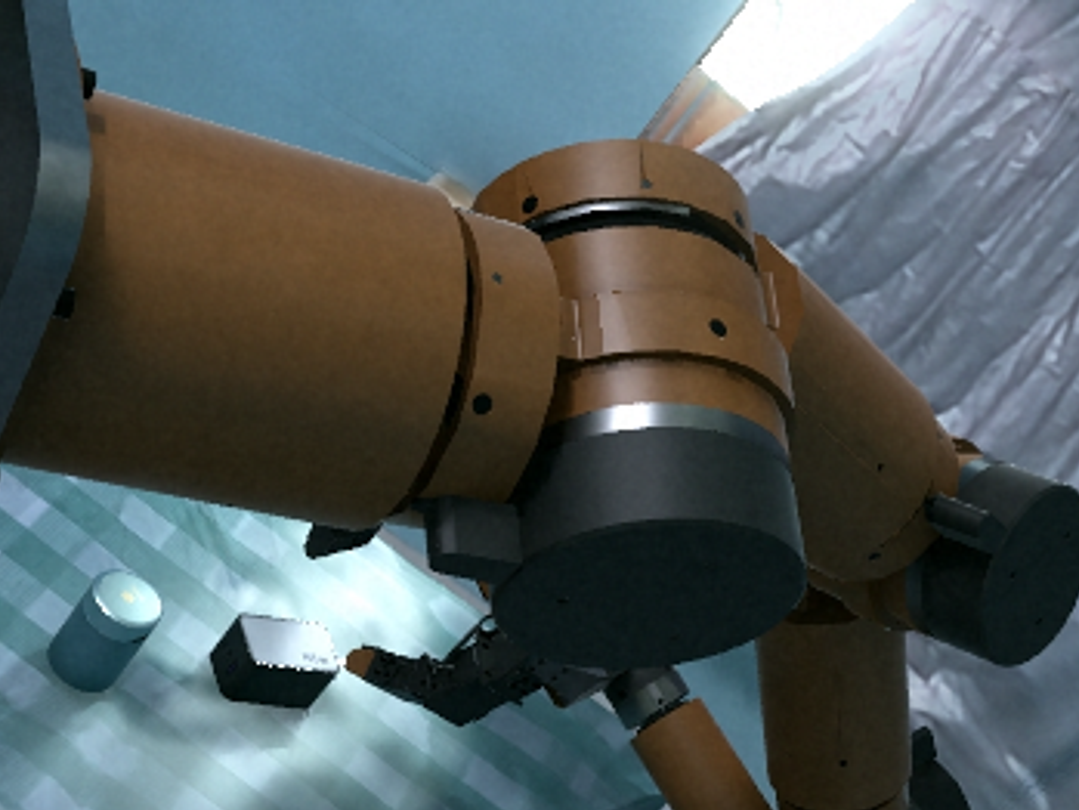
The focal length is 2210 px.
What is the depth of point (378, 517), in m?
0.80
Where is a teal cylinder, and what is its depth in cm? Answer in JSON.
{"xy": [97, 666], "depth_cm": 126.0}
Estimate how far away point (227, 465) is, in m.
0.76
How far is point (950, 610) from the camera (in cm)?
109.3
